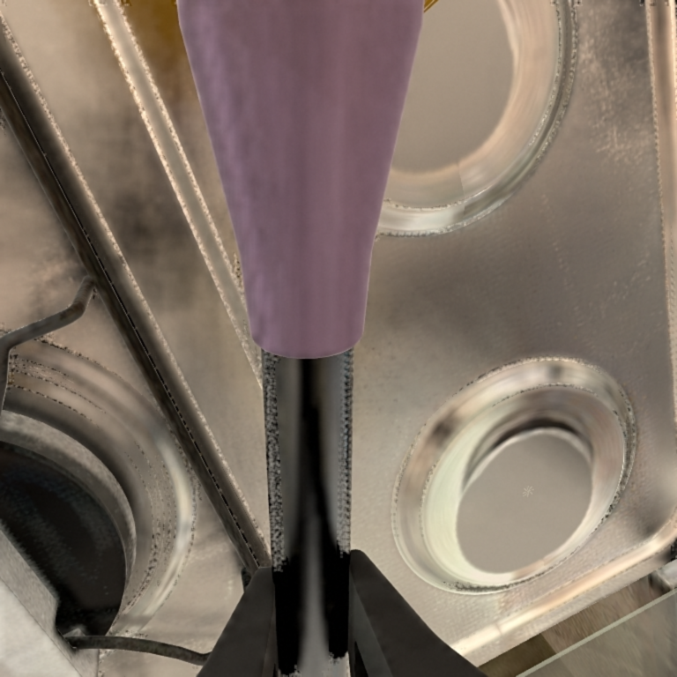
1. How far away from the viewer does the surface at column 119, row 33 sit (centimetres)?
approx. 18.6 cm
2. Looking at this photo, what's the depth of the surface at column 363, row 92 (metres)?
approx. 0.062 m
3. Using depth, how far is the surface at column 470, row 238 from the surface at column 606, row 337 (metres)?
approx. 0.096 m
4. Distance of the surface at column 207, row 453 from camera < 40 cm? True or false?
true
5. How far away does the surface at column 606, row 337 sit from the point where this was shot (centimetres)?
approx. 29.2 cm
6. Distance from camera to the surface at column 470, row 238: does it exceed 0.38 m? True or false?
false
